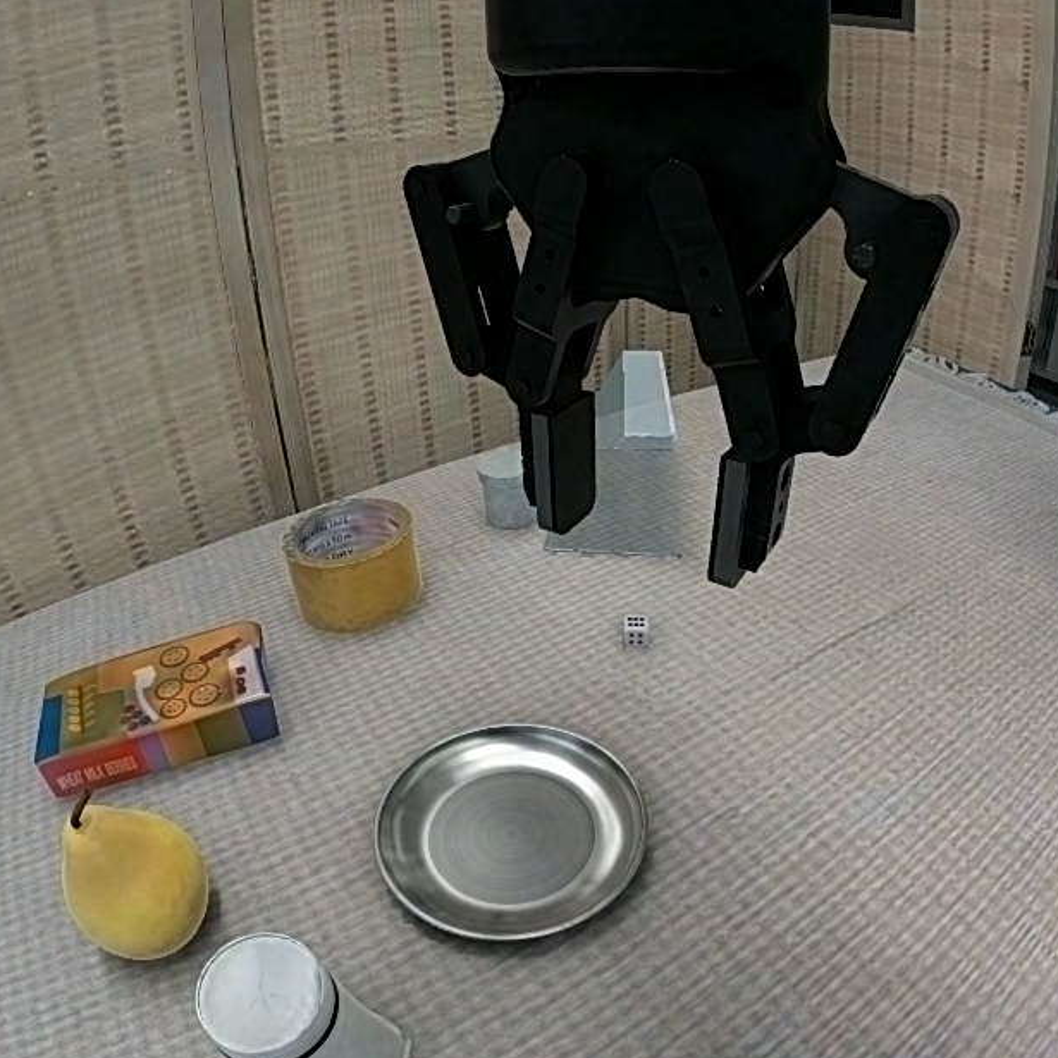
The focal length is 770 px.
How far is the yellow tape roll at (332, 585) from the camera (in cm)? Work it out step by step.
True size ≈ 9.2 cm
Opposite edges: (289, 576), (417, 554)
Apparent size = sqrt((417 - 289)^2 + (576 - 554)^2) = 130 px
Depth = focal length * true size / apparent size = 770 * 9.2 / 130 = 54.5 cm
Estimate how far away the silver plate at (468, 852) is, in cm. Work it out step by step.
True size ≈ 13.8 cm
Opposite edges: (373, 831), (648, 831)
Apparent size = 648 - 373 = 275 px
Depth = focal length * true size / apparent size = 770 * 13.8 / 275 = 38.6 cm
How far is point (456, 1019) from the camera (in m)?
0.301
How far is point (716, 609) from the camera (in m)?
0.532
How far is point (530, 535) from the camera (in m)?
0.620
